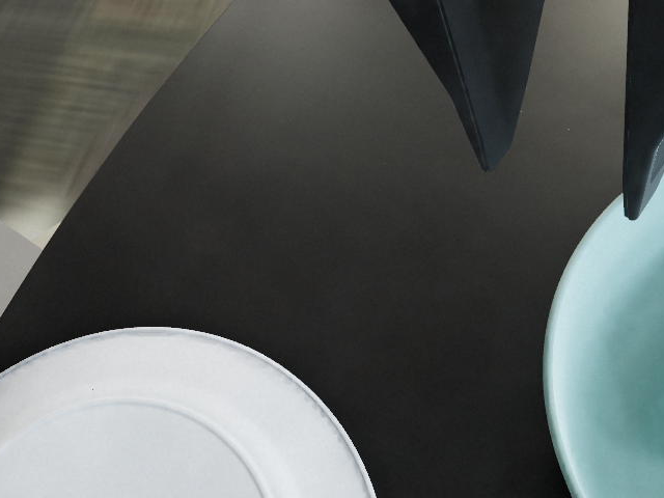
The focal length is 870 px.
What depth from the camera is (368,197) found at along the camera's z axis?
359 mm

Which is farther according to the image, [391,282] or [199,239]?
[199,239]

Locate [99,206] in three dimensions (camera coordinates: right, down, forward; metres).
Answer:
(-0.101, -0.018, 0.379)

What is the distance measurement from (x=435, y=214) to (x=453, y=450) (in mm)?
97

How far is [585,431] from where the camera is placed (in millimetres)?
273

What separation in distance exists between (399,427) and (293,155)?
0.13 m

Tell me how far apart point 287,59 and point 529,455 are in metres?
0.21

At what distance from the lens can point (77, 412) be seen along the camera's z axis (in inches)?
12.44

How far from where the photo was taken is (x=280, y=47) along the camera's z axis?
41.1cm

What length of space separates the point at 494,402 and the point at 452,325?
1.31 inches

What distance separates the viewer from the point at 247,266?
13.84 inches

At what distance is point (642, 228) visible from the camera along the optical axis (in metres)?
0.28

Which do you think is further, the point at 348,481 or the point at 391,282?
the point at 391,282

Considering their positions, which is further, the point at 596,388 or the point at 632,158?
the point at 596,388

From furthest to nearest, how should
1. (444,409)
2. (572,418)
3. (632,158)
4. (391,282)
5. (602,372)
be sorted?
(391,282)
(444,409)
(602,372)
(572,418)
(632,158)

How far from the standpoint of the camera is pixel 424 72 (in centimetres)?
38.9

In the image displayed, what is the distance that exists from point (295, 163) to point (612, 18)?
15.6 centimetres

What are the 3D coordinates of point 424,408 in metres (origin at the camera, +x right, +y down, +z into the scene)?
(0.033, 0.056, 0.309)

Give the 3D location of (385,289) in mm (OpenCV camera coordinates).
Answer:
(21, 16, 336)

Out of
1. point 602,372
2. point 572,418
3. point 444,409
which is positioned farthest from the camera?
point 444,409

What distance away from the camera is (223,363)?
1.069 feet

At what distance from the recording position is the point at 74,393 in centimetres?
32.3

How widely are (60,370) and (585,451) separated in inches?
7.63
